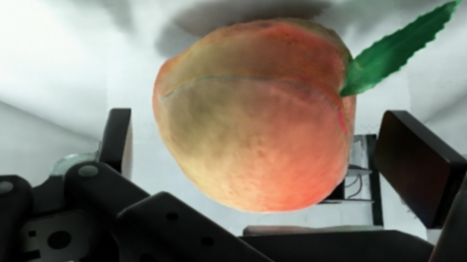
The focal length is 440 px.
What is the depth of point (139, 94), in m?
0.27
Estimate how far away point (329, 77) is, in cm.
14.1
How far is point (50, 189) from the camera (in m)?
0.11
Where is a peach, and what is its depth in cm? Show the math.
Location: (220, 123)
Edges: (304, 19), (323, 198)
Apparent size = √((323 − 304)² + (198 − 19)²) = 180 px
Actual size ≈ 6.2 cm
Distance from the camera = focal length × actual size / apparent size = 440 × 6.2 / 180 = 15.2 cm
